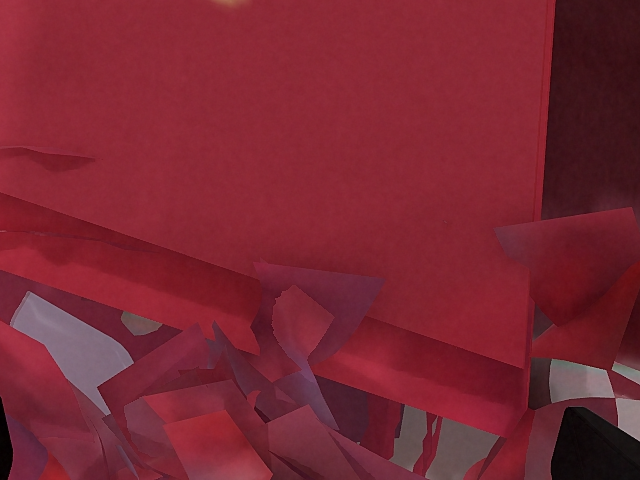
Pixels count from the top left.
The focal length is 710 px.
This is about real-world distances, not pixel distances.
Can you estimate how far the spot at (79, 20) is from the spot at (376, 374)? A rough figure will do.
8 centimetres
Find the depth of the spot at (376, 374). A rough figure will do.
13 centimetres
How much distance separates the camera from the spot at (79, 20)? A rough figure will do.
12 centimetres
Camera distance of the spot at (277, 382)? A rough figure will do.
13 centimetres
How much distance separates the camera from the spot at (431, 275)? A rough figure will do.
12 centimetres
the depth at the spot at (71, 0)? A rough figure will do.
12 centimetres
